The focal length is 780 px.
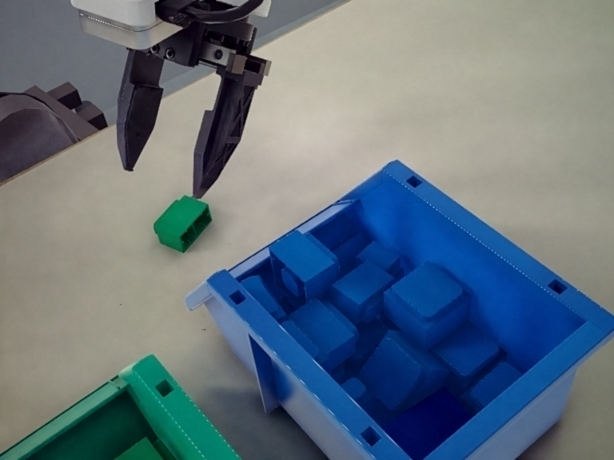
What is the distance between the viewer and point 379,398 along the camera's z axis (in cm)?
37.5

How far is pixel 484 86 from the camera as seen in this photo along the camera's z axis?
563mm

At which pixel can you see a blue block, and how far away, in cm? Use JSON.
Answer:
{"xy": [310, 259], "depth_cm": 39.2}

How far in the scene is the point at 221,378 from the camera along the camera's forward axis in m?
0.416

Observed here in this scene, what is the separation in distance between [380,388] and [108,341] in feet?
0.526

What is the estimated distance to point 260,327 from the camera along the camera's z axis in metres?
0.336

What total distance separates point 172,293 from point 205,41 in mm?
146

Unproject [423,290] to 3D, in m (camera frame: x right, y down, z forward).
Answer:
(0.057, 0.030, 0.383)

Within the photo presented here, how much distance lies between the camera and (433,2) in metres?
0.641

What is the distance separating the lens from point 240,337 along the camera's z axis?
397 millimetres

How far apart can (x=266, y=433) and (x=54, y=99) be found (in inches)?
54.26

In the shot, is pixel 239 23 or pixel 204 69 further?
pixel 204 69

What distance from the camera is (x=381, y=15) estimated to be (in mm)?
635

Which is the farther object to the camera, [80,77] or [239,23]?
[80,77]

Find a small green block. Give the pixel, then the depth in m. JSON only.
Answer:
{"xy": [188, 222], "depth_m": 0.474}

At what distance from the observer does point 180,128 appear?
55.8 cm

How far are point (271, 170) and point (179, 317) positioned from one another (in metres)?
0.127

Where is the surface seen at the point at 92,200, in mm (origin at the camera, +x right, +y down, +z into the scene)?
(-142, -20, 516)

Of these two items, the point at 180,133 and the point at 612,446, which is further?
the point at 180,133
